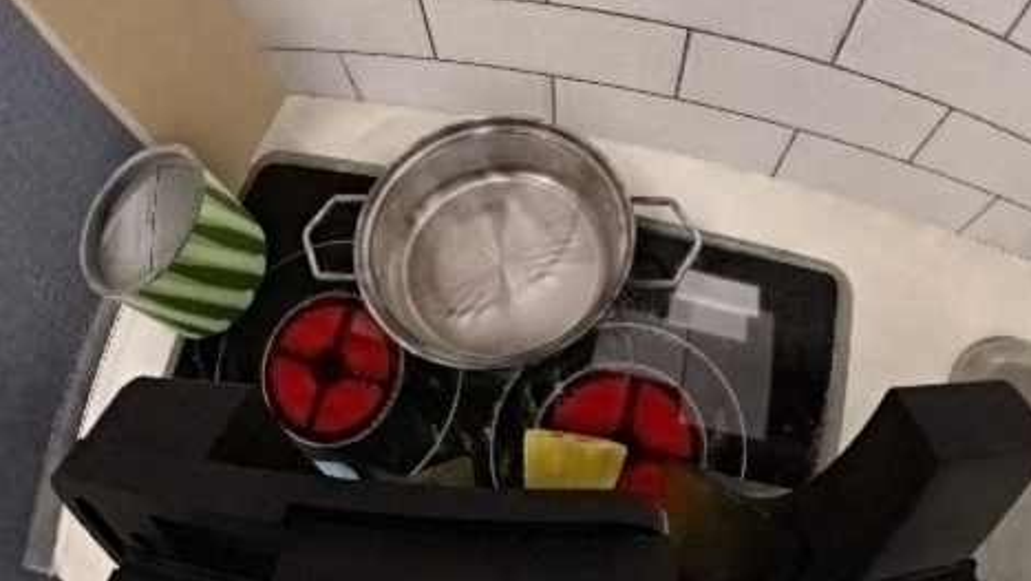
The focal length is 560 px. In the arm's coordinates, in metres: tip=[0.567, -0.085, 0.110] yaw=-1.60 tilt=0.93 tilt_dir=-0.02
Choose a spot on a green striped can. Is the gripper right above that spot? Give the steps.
Green striped can: at (151, 259)
Spot straight below the gripper: (569, 474)
Gap right in the image ≈ -0.155 m
Gap up in the image ≈ 0.063 m
Image right, in the arm's axes = (cos(yaw), sin(yaw)) = (cos(-1.60), sin(-1.60)) = (-0.029, -1.000)
Image up, in the arm's axes = (-sin(yaw), cos(yaw)) = (1.000, -0.029)
Move = gap right × image right + gap up × image up = -0.155 × (-0.029, -1.000) + 0.063 × (1.000, -0.029) = (0.067, 0.153) m
New position = tip + move = (0.567, -0.085) + (0.067, 0.153) = (0.634, 0.068) m
Length of the move = √(0.067² + 0.153²) = 0.167 m
Lined up (within 0.02 m)? 0.167 ≥ 0.02, so no
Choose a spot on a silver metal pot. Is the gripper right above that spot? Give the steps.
Silver metal pot: at (519, 191)
Spot straight below the gripper: (569, 474)
Gap right in the image ≈ -0.020 m
Gap up in the image ≈ 0.110 m
Image right, in the arm's axes = (cos(yaw), sin(yaw)) = (cos(-1.60), sin(-1.60)) = (-0.029, -1.000)
Image up, in the arm's axes = (-sin(yaw), cos(yaw)) = (1.000, -0.029)
Move = gap right × image right + gap up × image up = -0.020 × (-0.029, -1.000) + 0.110 × (1.000, -0.029) = (0.111, 0.017) m
New position = tip + move = (0.567, -0.085) + (0.111, 0.017) = (0.678, -0.068) m
Length of the move = √(0.111² + 0.017²) = 0.112 m
Lined up (within 0.02 m)? 0.112 ≥ 0.02, so no
